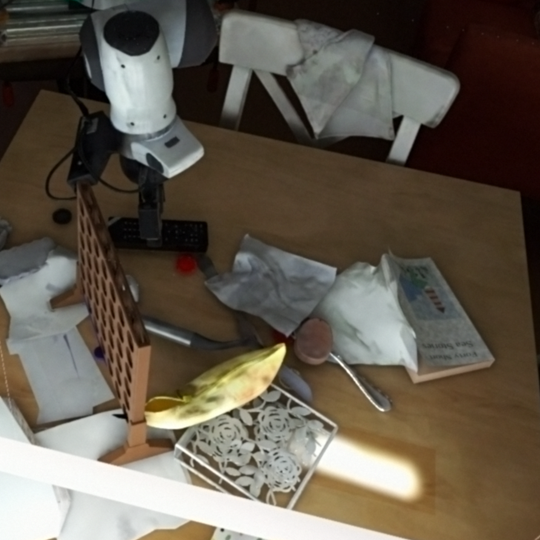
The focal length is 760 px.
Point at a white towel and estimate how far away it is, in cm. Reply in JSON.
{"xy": [336, 55], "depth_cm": 133.6}
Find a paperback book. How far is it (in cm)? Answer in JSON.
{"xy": [446, 321], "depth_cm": 112.7}
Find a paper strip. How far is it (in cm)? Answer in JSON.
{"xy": [56, 369], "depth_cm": 104.8}
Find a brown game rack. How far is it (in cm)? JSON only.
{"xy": [94, 244], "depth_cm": 91.2}
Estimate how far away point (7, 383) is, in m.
1.029
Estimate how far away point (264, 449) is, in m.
0.996
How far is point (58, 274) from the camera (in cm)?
113.8
